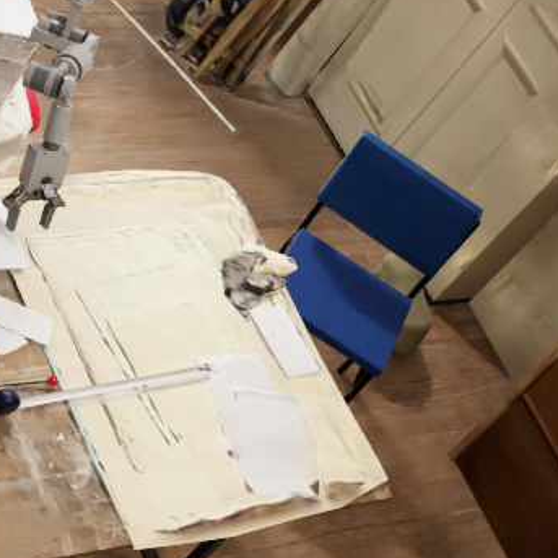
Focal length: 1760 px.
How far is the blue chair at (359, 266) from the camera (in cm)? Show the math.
Physical span ≈ 53.3 cm
Endpoints: (313, 334), (426, 170)
Span in pixels = √((426 − 313)² + (334 − 170)²) = 199 px
Distance = focal length × physical span ÷ span in pixels = 1760 × 53.3 ÷ 199 = 471.4 cm
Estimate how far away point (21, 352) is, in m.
3.840
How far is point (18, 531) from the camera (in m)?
3.556
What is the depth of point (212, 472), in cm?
387.5
